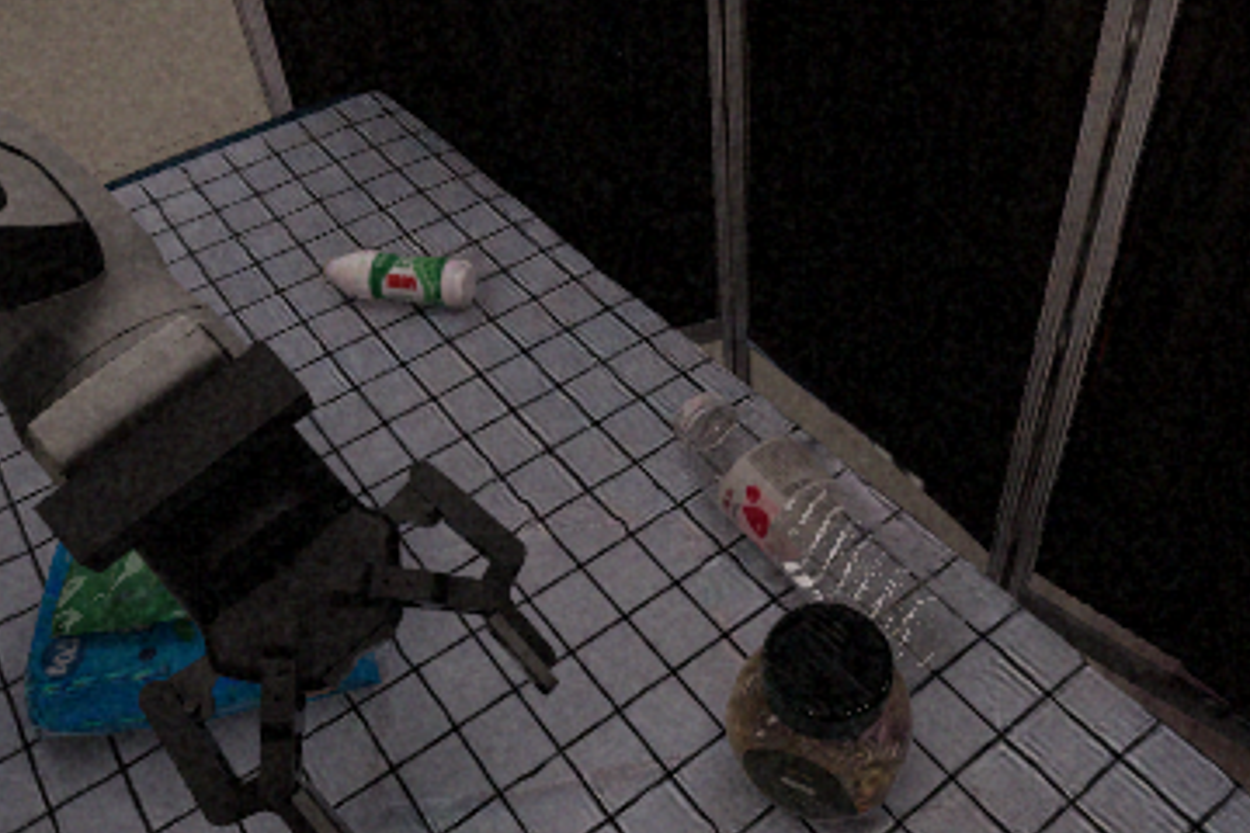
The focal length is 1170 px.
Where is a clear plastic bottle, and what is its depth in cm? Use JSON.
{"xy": [918, 629], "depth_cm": 61.3}
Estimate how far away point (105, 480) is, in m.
0.392
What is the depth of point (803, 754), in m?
0.554
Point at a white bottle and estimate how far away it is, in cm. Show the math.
Position in the image: (414, 282)
Opposite edges: (323, 270), (475, 284)
Span in pixels = √((475 - 323)² + (284 - 270)²) = 153 px
True span ≈ 12.2 cm
Distance from the camera = focal length · true span / span in pixels = 1170 · 12.2 / 153 = 93.3 cm
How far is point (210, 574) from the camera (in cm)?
43.2
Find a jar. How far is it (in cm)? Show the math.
Position in the image: (845, 765)
Opposite edges: (725, 718), (906, 755)
Span in pixels = √((906 - 725)² + (755 - 718)²) = 185 px
True span ≈ 8.9 cm
Distance from the camera = focal length · true span / span in pixels = 1170 · 8.9 / 185 = 56.3 cm
